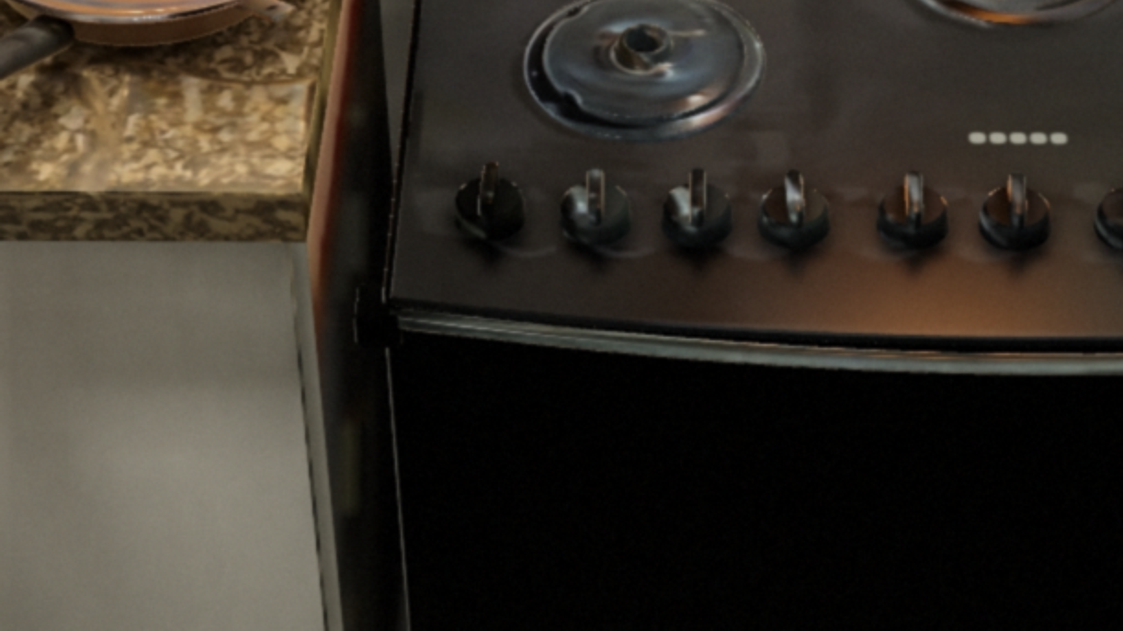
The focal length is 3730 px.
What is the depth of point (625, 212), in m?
2.314
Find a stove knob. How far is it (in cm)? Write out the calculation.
Location: (482, 203)
Endpoints: (465, 183), (513, 235)
Apparent size = sqrt((513 - 465)^2 + (235 - 183)^2) = 71 px
True size ≈ 4.5 cm
Depth = focal length * true size / apparent size = 3730 * 4.5 / 71 = 236.4 cm
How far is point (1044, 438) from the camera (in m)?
2.355
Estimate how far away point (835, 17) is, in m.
2.479
